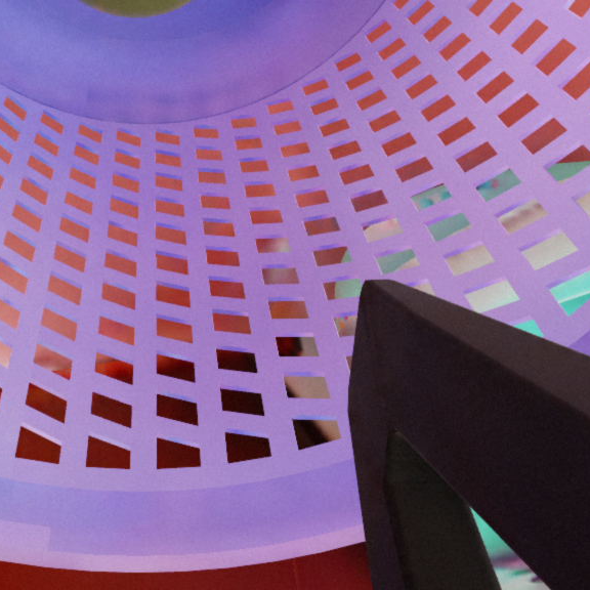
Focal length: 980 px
Q: how far is the hand from the purple plastic basket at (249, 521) at the finger tips
Tell me briefly.
A: Around 135 mm, I'd say.
Q: How far in front of the end effector tip, along its axis, is the spot at (155, 77)? Tell me briefly.
A: Around 306 mm forward.
Q: What's the approach distance from the fingertips to the spot at (109, 59)? Tell me briefly.
A: Around 320 mm forward.
Q: Is the gripper's aim off the spot at (155, 77) by no more than 50 mm? True or false?
A: False.
